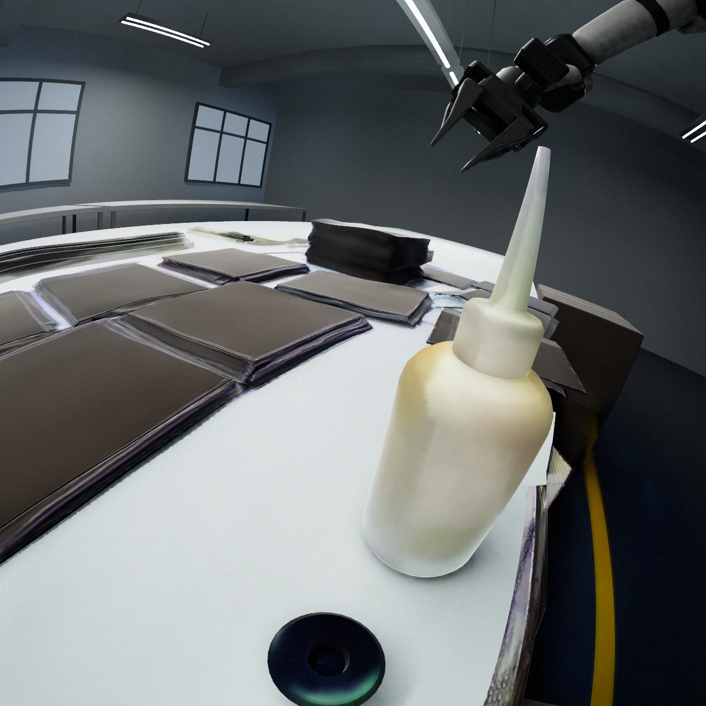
The depth of the black thread spool @ [318, 669] is 7.3 cm.
Relative to the camera, the squeeze bottle @ [445, 434] sits at a depth of 10.3 cm.
Comparing point [337, 579] and point [109, 245], the more distant object is point [109, 245].
Point [585, 482] is more remote from the camera than point [350, 478] by 111.8 cm.
When point [563, 346] and point [22, 567] are compared by distance to the camera, the closer is point [22, 567].
The camera sees point [349, 372] at a depth of 31.4 cm.
